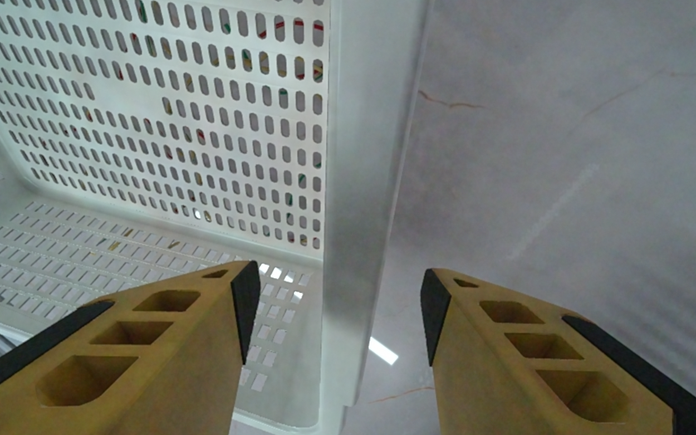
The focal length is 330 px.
Comparing the white basket at pixel (303, 393) with pixel (141, 259), the object at greater depth is pixel (141, 259).
The picture puts pixel (635, 101) at a depth of 8.8in.
Measured from the camera, the closer of pixel (512, 31) and pixel (376, 271) is pixel (376, 271).
From the viewpoint of this photo, pixel (156, 38) is 6.9in away.
The distance of pixel (512, 31) from the white basket at pixel (303, 393) is about 10.7in.
